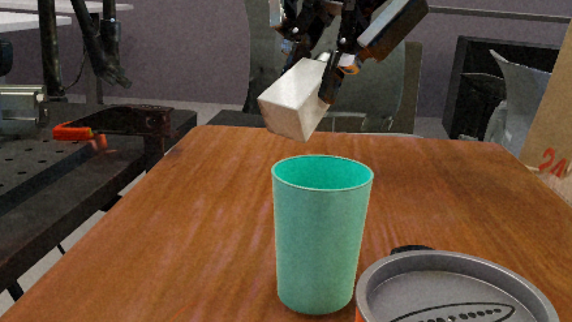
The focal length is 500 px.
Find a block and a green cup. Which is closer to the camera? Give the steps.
Block: pixel (288, 116), depth ~ 35.5 cm
Green cup: pixel (317, 254), depth ~ 22.8 cm
Compare the depths: 22.8 < 35.5
Answer: green cup
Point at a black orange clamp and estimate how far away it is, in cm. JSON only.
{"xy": [119, 115], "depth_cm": 45.1}
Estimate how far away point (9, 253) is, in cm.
28.6
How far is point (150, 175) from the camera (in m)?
0.396
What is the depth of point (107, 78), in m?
0.669
